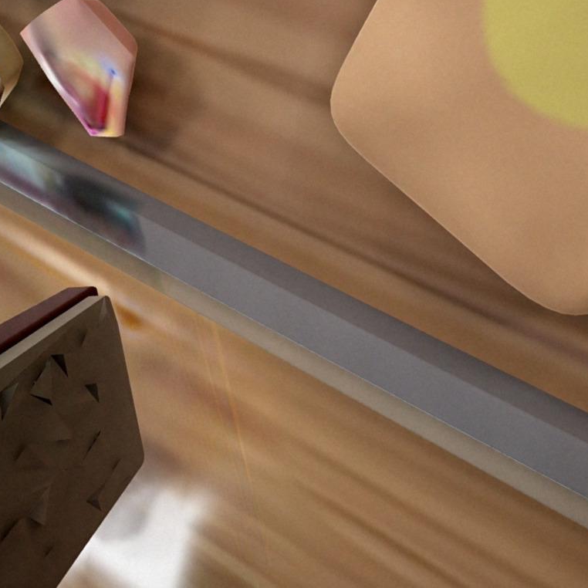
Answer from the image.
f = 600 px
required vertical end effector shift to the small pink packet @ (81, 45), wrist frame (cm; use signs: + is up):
+5
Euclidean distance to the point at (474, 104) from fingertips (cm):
16
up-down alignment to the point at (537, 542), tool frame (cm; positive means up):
-18
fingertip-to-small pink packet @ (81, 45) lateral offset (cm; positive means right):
-16
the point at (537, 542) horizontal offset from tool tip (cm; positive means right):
+7
